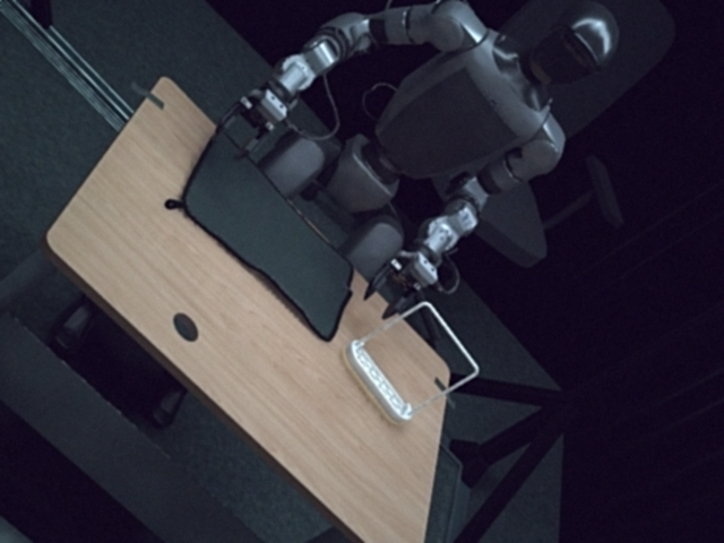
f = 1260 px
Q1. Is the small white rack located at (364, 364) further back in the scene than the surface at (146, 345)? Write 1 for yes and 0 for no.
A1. 1

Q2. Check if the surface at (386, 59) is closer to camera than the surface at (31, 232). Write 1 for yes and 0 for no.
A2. 0

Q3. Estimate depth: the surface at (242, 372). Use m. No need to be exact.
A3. 1.9 m

